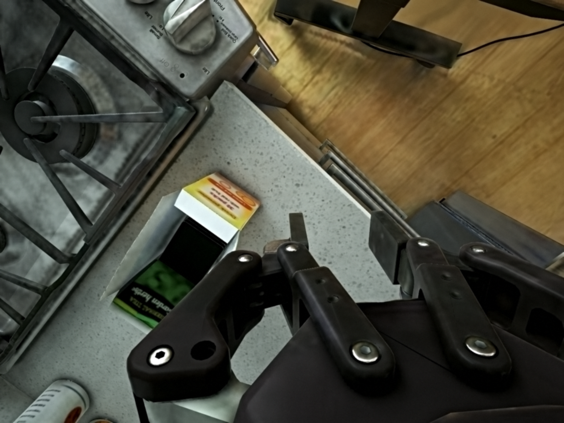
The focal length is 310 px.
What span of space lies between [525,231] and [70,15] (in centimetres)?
98.8

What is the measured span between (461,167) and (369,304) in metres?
1.32

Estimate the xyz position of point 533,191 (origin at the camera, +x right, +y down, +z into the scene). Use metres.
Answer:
(0.976, -0.076, 1.205)

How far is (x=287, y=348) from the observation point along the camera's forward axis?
8.0cm

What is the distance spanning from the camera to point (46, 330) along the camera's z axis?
497 millimetres

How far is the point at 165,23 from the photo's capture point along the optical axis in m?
0.32

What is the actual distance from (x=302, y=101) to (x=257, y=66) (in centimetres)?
80.0

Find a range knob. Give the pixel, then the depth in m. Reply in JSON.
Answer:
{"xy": [179, 23], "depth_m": 0.299}

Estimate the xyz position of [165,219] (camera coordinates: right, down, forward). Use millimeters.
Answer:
(-119, 8, 315)

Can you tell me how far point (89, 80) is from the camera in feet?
1.30

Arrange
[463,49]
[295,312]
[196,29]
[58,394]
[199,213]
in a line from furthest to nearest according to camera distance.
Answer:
1. [463,49]
2. [58,394]
3. [196,29]
4. [199,213]
5. [295,312]

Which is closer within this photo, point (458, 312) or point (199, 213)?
point (458, 312)

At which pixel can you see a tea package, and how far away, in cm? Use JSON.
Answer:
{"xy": [128, 303], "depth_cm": 31.9}

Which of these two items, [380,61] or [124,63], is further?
[380,61]

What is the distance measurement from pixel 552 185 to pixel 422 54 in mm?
742

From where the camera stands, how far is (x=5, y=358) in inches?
18.58

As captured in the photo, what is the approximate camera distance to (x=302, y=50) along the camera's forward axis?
3.774ft

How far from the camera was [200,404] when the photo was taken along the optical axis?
0.07 m

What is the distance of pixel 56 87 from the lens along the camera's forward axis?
370 mm
